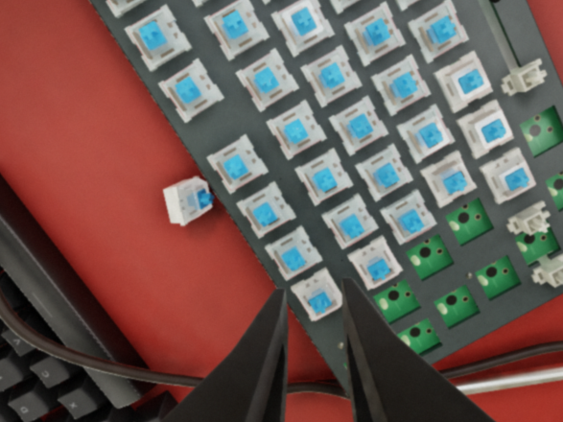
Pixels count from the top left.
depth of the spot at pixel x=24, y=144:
14.5 centimeters
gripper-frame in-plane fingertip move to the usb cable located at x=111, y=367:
8.1 centimeters left, 5.3 centimeters down
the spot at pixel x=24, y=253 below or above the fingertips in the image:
above
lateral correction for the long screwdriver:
8.6 centimeters right
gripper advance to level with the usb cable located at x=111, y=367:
1.8 centimeters
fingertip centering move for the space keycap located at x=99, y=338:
8.9 centimeters left, 4.6 centimeters down
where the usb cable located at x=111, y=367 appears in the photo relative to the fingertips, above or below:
below
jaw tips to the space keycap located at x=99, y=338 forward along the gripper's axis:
2.6 centimeters
